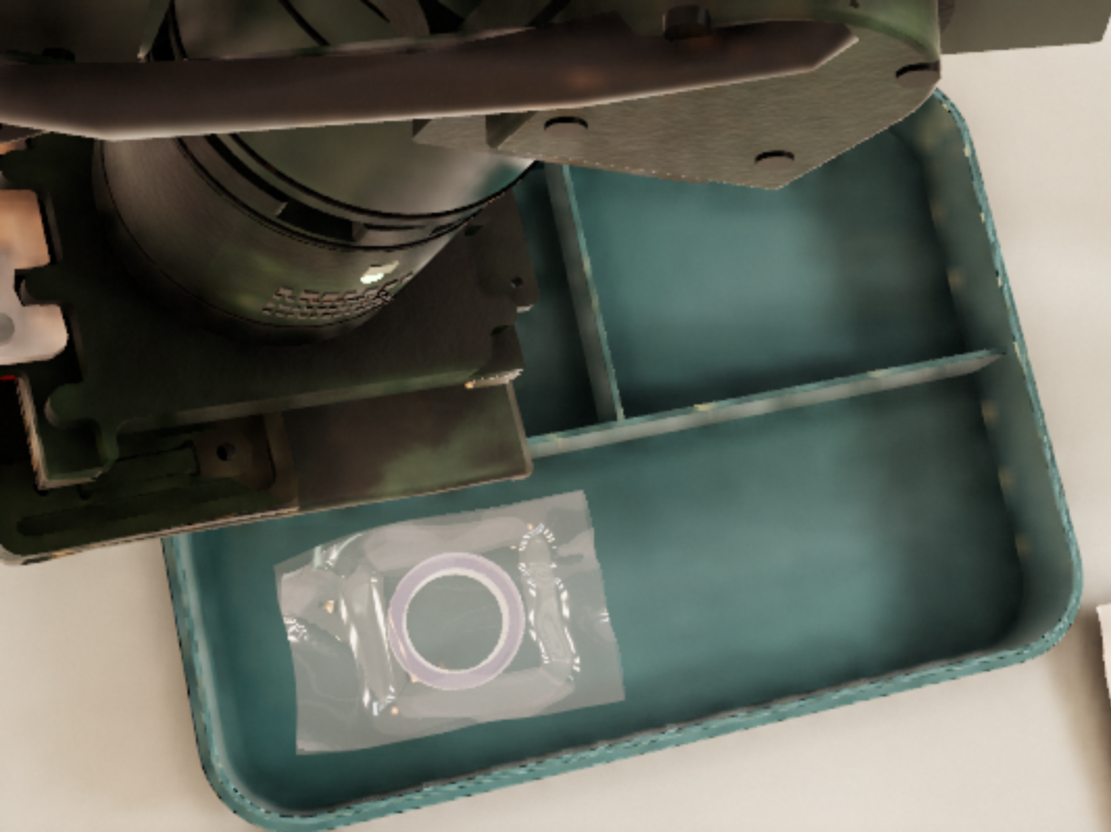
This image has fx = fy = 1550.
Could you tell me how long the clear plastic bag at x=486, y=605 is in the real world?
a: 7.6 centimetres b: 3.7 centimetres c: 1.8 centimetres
a: 7.6 centimetres
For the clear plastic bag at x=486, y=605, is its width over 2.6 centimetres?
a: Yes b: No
a: Yes
